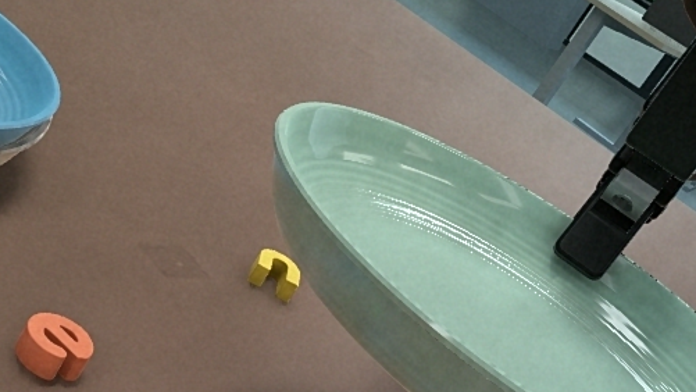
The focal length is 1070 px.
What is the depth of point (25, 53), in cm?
50.5
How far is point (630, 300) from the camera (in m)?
0.411
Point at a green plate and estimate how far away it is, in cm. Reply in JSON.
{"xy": [399, 223], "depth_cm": 38.8}
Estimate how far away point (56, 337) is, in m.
0.366
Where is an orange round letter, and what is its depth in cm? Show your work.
Position in the image: (71, 344)
Edges: (22, 332), (85, 364)
Span in pixels = sqrt((85 - 22)^2 + (364 - 332)^2) = 71 px
Actual span ≈ 2.4 cm
Distance from the camera = focal length * actual span / span in pixels = 1070 * 2.4 / 71 = 36.2 cm
